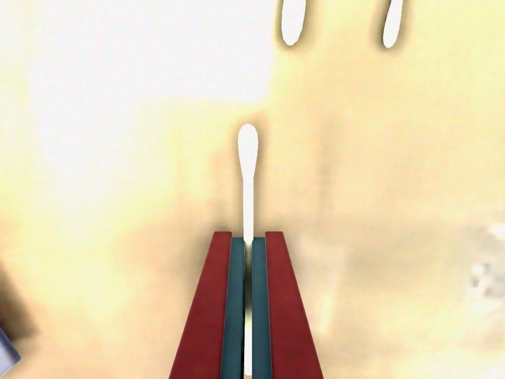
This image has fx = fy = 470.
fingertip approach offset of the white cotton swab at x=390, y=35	0.5 inches.
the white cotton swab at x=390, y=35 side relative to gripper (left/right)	Right.
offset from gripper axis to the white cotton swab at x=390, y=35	Right by 1.2 inches; up by 2.1 inches.
